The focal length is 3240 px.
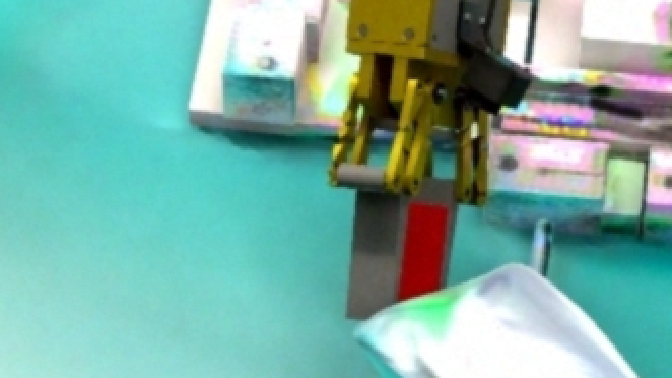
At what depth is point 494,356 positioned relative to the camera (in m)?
1.439

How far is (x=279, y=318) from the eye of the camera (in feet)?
5.164

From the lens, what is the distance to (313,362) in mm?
1558

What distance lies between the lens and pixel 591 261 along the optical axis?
1.594 metres

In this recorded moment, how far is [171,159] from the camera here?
1.632 meters

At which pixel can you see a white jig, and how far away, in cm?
[585, 135], 160.7 cm

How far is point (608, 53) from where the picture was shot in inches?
63.90

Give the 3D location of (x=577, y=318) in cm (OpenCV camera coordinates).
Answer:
(11.1, 5.9, 148.6)

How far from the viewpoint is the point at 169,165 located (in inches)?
64.16

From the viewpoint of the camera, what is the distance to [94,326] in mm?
1571

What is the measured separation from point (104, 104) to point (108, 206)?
65 millimetres

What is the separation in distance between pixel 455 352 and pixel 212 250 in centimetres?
19.9

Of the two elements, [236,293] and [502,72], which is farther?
[236,293]

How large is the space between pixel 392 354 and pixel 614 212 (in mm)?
196

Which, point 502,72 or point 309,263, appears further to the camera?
point 309,263

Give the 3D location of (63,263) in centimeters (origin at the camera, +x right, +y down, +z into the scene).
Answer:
(-13.4, 3.7, 159.4)

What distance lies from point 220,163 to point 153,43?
8.6 centimetres
